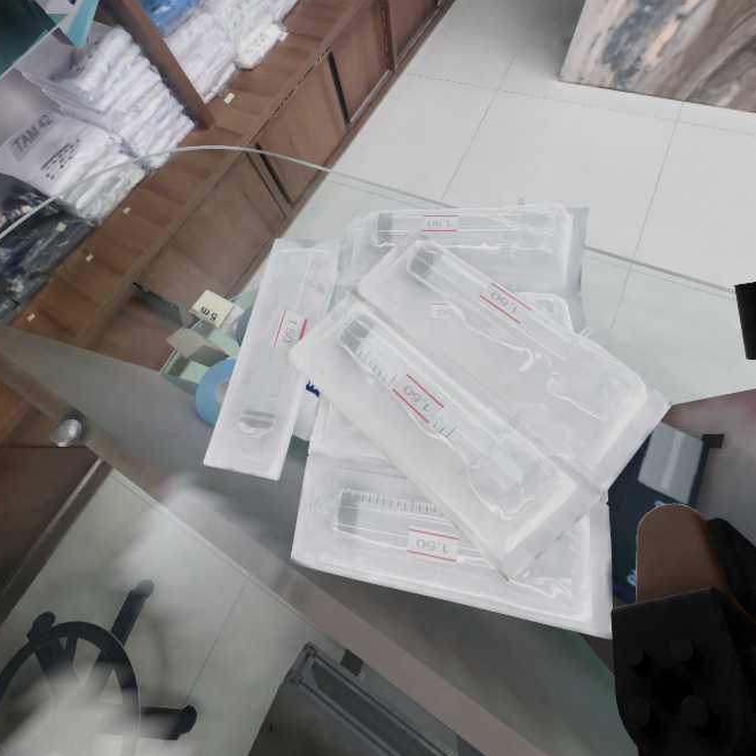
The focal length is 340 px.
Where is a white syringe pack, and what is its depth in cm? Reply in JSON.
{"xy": [253, 393], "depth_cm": 17.8}
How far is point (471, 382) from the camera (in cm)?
16.4
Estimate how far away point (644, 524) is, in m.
0.088
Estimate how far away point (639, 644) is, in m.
0.062
